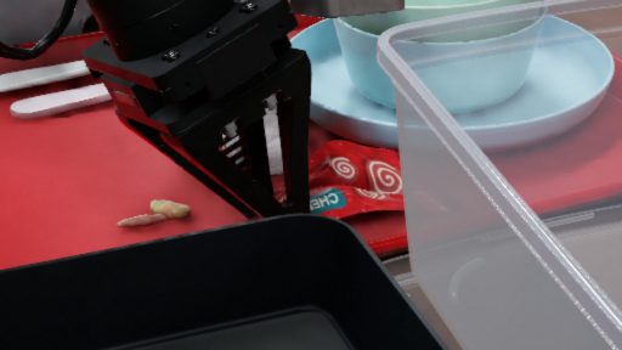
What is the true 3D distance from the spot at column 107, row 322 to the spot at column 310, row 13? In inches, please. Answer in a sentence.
The direct distance between the spot at column 107, row 322 and the spot at column 310, row 13 works out to 6.3 inches.
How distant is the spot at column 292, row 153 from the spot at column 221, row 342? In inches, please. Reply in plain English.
Straight-line distance, the spot at column 221, row 342 to the spot at column 292, row 153: 3.5 inches.
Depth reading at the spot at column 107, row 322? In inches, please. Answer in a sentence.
Along the camera's viewing axis, the spot at column 107, row 322 is 20.0 inches out.
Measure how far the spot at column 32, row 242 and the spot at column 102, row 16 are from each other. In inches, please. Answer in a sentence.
The Euclidean distance from the spot at column 32, row 242 to the spot at column 102, row 16 measures 4.9 inches.
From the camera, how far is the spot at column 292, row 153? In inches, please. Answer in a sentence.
The camera depth at the spot at column 292, row 153 is 21.6 inches.
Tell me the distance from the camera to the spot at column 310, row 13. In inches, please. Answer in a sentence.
In camera coordinates, the spot at column 310, row 13 has a depth of 21.9 inches.
